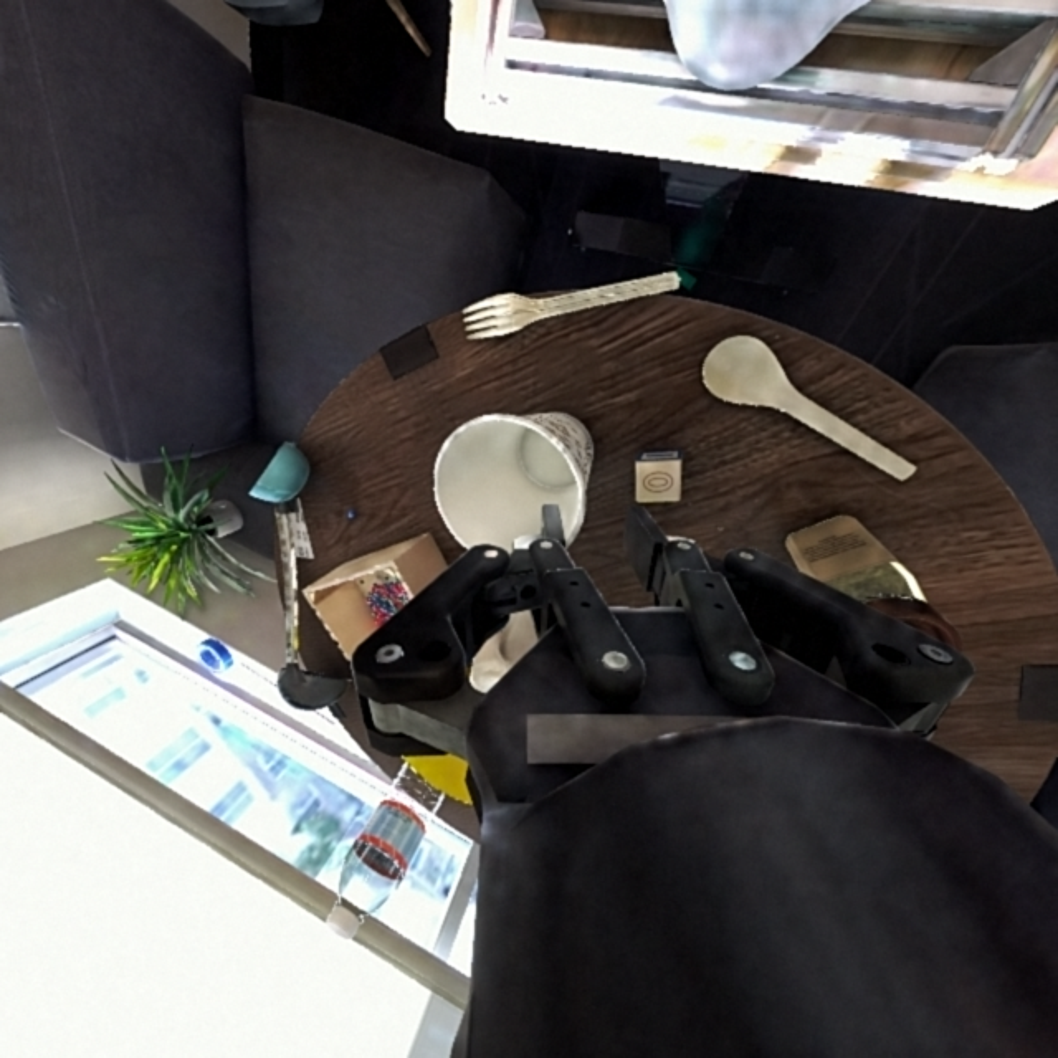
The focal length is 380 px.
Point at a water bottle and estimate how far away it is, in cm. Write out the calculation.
Position in the image: (399, 817)
Endpoints: (362, 829), (411, 860)
Apparent span = sqrt((411 - 362)^2 + (860 - 829)^2) = 58 px
True span: about 6.1 cm
Distance from the camera = focal length * true span / apparent span = 380 * 6.1 / 58 = 40.0 cm
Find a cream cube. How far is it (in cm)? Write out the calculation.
Position in the image: (662, 476)
Endpoints: (659, 451), (659, 502)
Apparent span = 502 - 451 = 51 px
True span: about 3.6 cm
Distance from the camera = focal length * true span / apparent span = 380 * 3.6 / 51 = 26.8 cm
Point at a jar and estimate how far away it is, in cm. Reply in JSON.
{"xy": [842, 554], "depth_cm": 22.6}
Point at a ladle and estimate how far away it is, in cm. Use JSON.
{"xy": [290, 528], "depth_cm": 43.0}
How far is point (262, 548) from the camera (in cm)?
120.6
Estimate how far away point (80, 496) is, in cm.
113.2
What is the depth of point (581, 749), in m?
0.062
